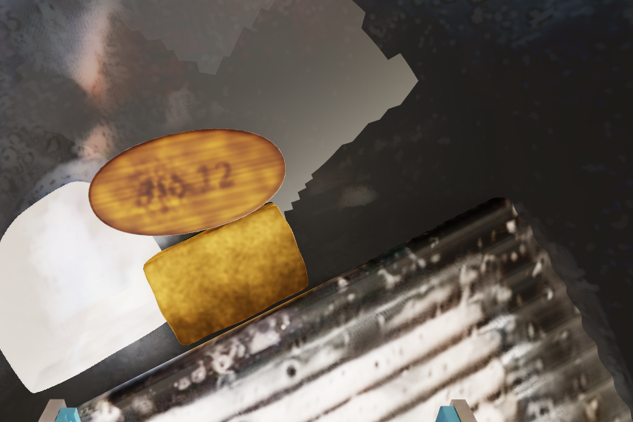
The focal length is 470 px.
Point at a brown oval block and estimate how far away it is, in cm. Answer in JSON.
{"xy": [155, 182], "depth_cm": 30.9}
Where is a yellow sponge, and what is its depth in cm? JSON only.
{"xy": [227, 295], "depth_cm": 34.4}
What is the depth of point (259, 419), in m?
0.276
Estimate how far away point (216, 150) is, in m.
0.313
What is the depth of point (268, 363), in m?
0.278
